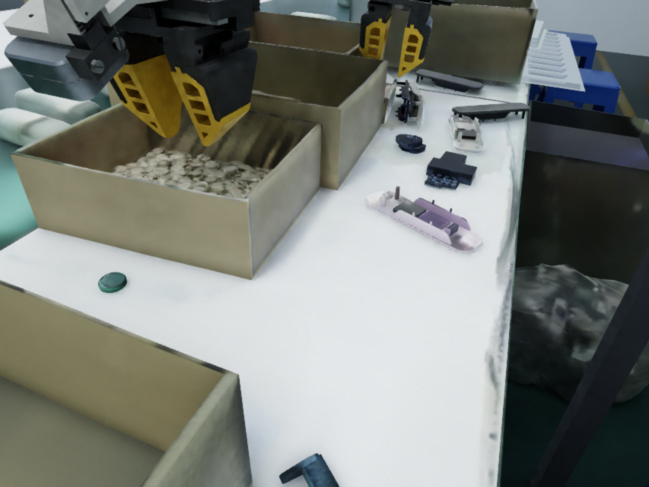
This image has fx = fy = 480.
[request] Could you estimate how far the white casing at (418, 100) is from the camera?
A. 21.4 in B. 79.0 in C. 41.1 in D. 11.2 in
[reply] A
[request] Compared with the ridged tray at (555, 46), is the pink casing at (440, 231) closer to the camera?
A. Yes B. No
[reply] A
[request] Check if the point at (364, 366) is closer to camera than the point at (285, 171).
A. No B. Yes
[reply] B
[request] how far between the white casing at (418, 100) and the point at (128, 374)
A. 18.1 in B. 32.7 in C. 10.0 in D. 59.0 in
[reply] A
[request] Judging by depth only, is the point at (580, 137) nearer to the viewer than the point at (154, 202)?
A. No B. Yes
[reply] A
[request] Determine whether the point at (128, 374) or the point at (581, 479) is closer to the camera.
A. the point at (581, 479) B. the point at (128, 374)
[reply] B
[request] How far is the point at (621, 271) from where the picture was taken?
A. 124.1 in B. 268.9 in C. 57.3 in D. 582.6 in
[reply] C
